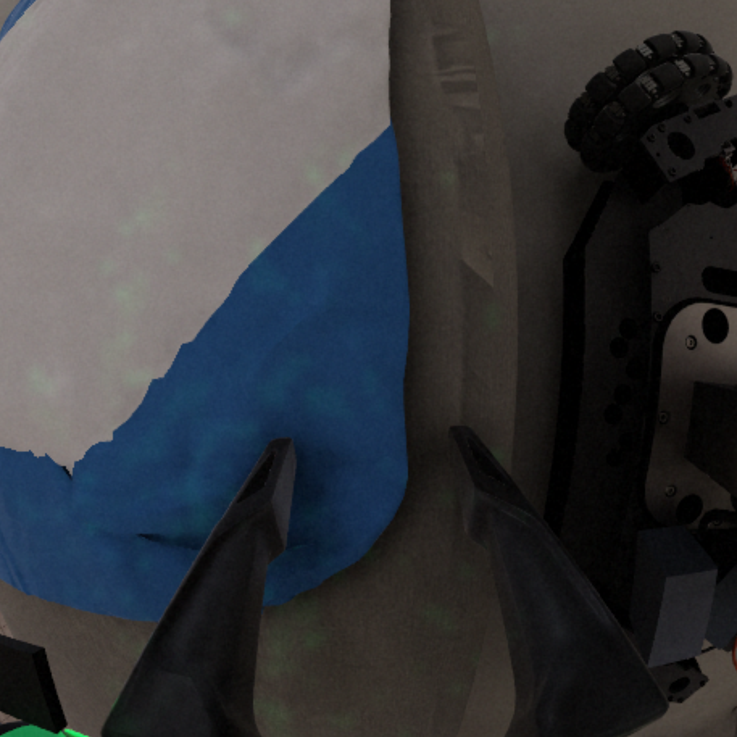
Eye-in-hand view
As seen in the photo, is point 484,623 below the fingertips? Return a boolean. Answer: True.
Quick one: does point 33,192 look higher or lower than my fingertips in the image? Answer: Higher.
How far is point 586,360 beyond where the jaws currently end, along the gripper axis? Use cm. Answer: 18.7 centimeters.
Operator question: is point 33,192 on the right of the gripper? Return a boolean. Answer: False
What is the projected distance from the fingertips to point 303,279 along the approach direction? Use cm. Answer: 1.8 centimeters.
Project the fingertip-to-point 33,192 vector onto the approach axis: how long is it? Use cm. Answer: 6.0 centimeters.
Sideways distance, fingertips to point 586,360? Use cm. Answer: 18.4 centimeters right.
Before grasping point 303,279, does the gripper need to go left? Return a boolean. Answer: True
